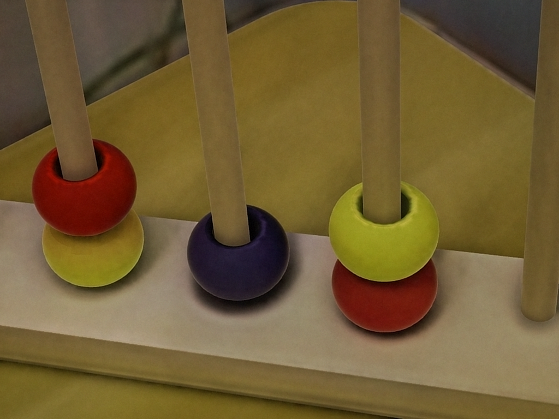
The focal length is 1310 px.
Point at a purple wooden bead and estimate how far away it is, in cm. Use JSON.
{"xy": [232, 264], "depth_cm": 35.2}
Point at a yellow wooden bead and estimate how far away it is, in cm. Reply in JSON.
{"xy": [361, 250], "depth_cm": 32.9}
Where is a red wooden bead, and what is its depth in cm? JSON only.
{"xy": [117, 197], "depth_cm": 34.9}
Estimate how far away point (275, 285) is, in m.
0.368
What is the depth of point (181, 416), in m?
0.360
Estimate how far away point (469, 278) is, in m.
0.366
